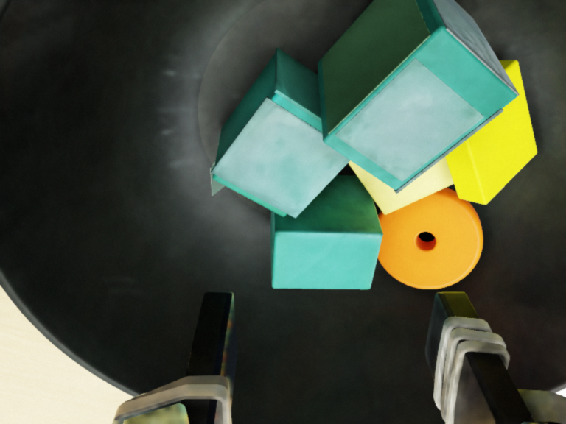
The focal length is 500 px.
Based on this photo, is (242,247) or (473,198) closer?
(473,198)

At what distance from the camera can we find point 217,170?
138 mm

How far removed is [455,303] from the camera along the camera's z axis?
0.11m

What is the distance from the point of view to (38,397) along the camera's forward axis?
10.94 inches

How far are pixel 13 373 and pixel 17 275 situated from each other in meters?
0.18

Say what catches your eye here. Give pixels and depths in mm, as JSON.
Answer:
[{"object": "green block", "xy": [397, 62], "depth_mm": 106}]

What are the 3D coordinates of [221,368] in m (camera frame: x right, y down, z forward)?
(-0.012, 0.031, 0.097)

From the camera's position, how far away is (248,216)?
0.18 meters

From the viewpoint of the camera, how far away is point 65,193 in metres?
0.14

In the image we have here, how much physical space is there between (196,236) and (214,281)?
18mm

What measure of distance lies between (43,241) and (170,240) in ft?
0.16

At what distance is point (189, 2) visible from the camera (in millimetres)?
132

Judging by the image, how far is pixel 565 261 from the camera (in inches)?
6.08

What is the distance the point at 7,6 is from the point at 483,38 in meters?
0.11

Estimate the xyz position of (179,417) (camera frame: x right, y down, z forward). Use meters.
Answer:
(-0.016, 0.031, 0.074)

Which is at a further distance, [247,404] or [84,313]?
[247,404]

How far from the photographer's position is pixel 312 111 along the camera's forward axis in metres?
0.13
